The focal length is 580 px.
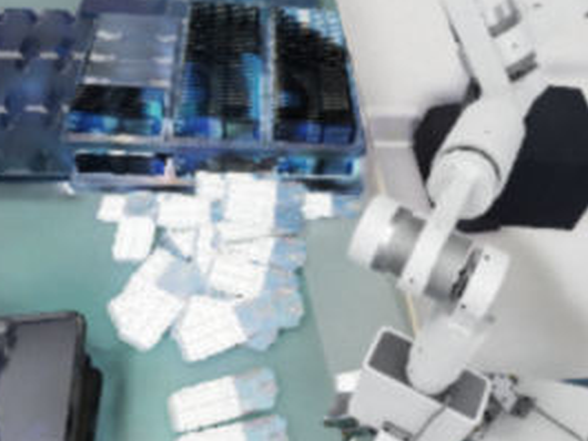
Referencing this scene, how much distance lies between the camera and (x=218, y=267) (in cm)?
78.8

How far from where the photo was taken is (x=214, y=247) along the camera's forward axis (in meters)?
0.807

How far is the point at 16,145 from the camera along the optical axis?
2.978 feet

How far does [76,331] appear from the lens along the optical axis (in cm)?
61.6

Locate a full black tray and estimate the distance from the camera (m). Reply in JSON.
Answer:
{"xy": [265, 87], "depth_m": 0.955}

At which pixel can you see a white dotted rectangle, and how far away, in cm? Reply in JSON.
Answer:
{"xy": [222, 439], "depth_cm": 66.0}

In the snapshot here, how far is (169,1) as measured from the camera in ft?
3.663

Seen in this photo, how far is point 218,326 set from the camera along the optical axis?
73.9 centimetres

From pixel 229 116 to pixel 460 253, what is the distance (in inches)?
22.15

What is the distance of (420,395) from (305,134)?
50.2cm

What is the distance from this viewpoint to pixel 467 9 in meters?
0.497

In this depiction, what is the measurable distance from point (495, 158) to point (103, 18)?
0.832m

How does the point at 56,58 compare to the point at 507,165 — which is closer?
the point at 507,165

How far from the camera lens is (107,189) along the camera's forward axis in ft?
2.880

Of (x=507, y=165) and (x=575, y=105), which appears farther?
(x=575, y=105)

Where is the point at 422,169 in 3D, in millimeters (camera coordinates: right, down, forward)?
(463, -185, 2037)

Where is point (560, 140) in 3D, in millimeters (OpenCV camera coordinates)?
(830, -250, 1735)

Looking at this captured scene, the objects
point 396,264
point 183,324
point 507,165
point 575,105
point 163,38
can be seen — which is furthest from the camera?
point 575,105

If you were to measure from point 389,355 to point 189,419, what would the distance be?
0.310 metres
